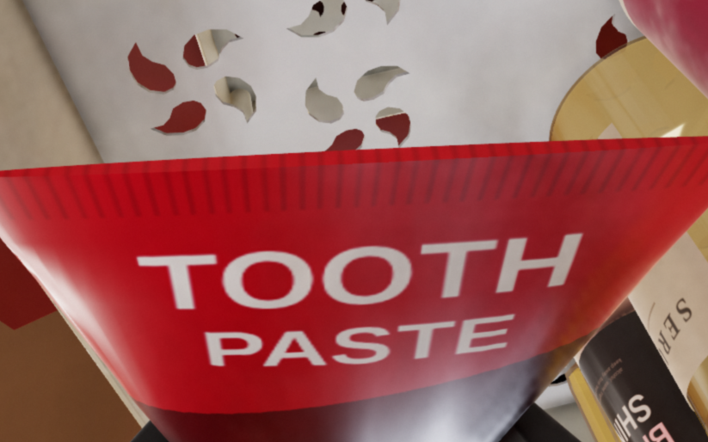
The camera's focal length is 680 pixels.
Q1. which one is more distant the spot at pixel 549,46 or the spot at pixel 35,195
A1. spot at pixel 549,46

Q2. I need to know: is the spot at pixel 33,290 nearer the camera than the red toothpaste tube at 468,254 is?
A2. no

Q3. how far away is the spot at pixel 322,383 from the camera in this shot
Use cm.
A3. 6.4

